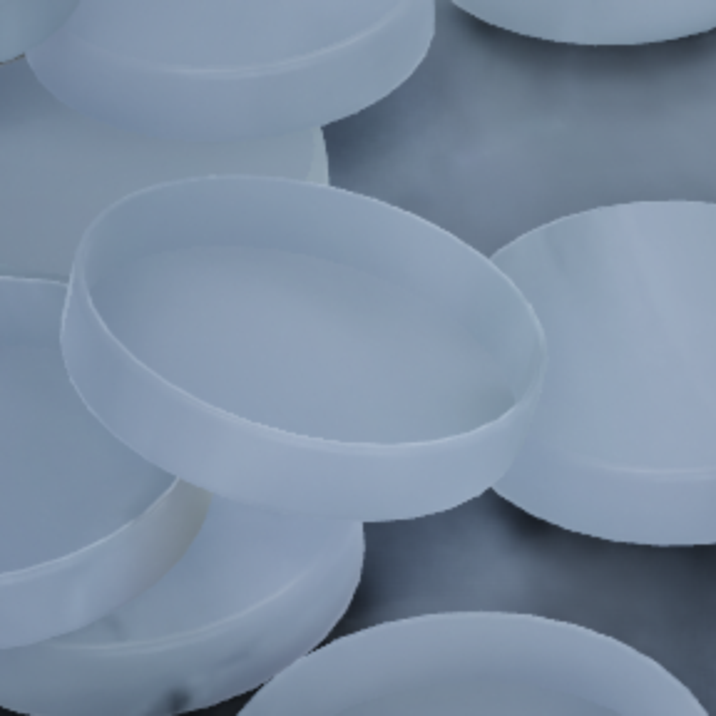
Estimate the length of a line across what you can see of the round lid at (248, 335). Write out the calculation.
Real span ≈ 5.1 cm
Opposite edges: (67, 290), (536, 407)
Apparent span = √((536 - 67)² + (407 - 290)²) = 483 px
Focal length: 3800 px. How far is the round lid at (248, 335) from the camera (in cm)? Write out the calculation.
Depth = focal length · real span / apparent span = 3800 · 5.1 / 483 = 40.1 cm
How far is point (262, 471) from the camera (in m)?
0.39
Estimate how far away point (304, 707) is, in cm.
39.2
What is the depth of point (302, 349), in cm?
41.7
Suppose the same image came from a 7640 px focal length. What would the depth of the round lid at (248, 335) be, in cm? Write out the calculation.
Depth = focal length · real span / apparent span = 7640 · 5.1 / 483 = 80.7 cm
